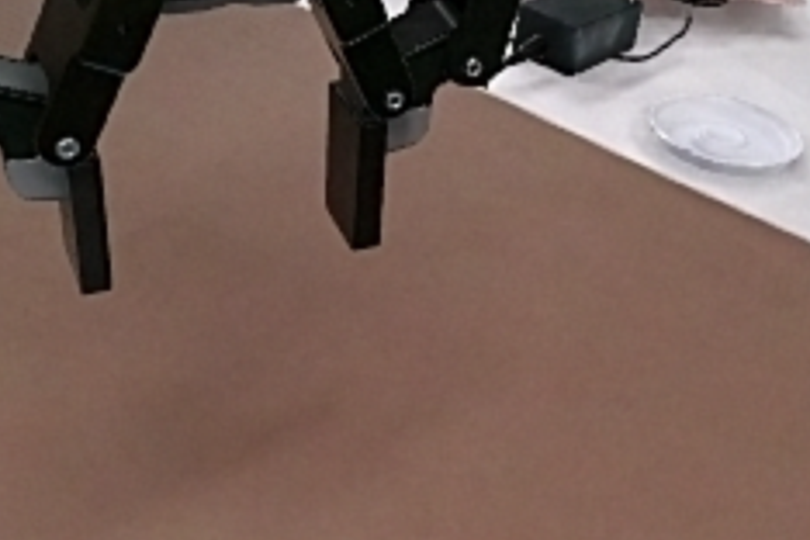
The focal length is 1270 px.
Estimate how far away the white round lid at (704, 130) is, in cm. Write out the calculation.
Actual size: about 9.7 cm
Opposite edges: (651, 120), (802, 150)
Size in pixels = sqrt((802 - 651)^2 + (150 - 120)^2) = 154 px
Depth = focal length * actual size / size in pixels = 1270 * 9.7 / 154 = 80.0 cm
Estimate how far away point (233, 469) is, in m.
0.50
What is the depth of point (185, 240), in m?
0.63
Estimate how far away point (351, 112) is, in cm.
29.7
